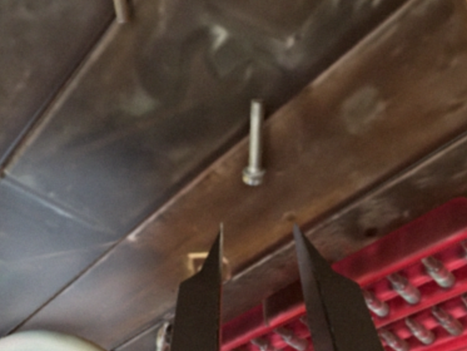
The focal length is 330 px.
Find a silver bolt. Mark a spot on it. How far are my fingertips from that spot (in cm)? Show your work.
Where the fingertips would meet: pixel (258, 227), depth ≈ 12.6 cm
Silver bolt: pixel (251, 177), depth ≈ 17.1 cm
Forward = object depth − fingertip depth = 17.1 − 12.6 = 4.5 cm
Right of the fingertips ≈ 0.0 cm
Down from the fingertips ≈ -2.1 cm
Straight-line distance = √(forward² + right² + down²) = √(4.5² + 0.0² + (-2.1)²) = 5.0 cm
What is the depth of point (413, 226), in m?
0.199
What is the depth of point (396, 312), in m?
0.231
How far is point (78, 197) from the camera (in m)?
0.194
